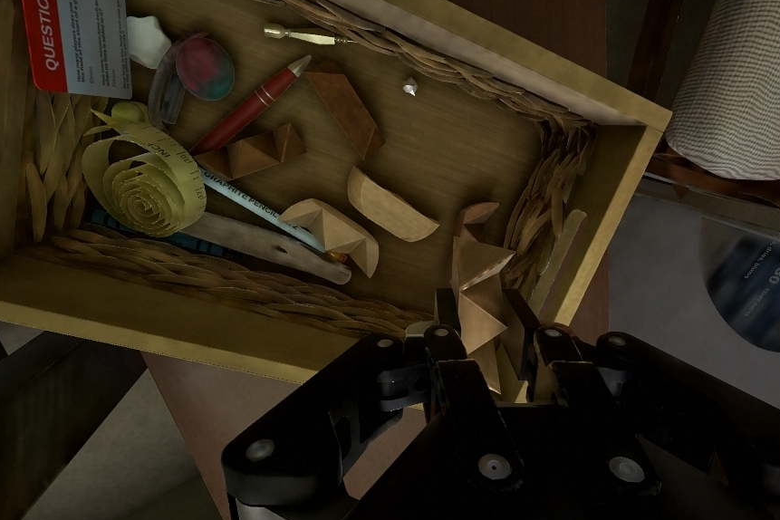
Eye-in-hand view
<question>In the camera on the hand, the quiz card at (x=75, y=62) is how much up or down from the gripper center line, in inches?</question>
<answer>Offset is 4.1 in up.</answer>
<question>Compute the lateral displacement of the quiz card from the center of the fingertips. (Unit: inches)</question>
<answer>7.3 in left to line up with the quiz card.</answer>
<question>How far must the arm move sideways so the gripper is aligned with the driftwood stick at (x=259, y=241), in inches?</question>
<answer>I'd say 5.2 in left.</answer>
